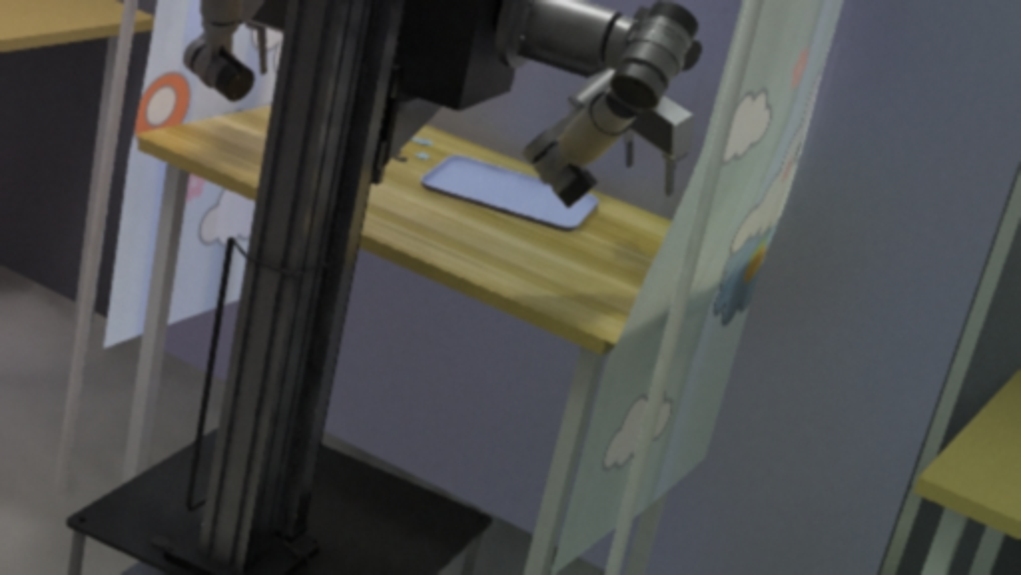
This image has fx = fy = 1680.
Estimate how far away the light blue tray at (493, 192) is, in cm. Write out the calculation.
Physical size ≈ 29.7 cm
Opposite edges: (433, 169), (587, 216)
Size in the image = √((587 − 433)² + (216 − 169)²) = 161 px
Depth = focal length × physical size ÷ size in the image = 1680 × 29.7 ÷ 161 = 309.9 cm
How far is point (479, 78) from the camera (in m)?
2.37
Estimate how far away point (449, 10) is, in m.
2.31
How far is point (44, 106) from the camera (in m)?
3.86
